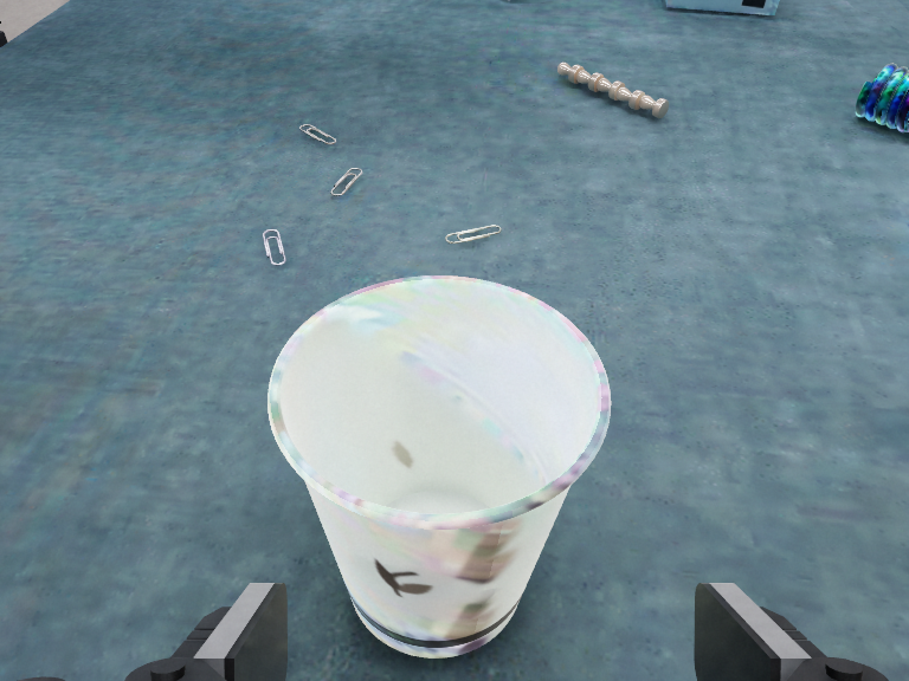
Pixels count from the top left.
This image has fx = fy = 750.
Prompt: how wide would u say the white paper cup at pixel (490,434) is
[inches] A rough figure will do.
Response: 3 inches.

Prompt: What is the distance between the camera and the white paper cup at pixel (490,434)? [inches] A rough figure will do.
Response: 9 inches.

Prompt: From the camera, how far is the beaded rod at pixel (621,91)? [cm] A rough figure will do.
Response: 47 centimeters.

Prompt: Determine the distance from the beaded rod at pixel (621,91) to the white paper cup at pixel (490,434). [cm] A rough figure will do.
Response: 32 centimeters.

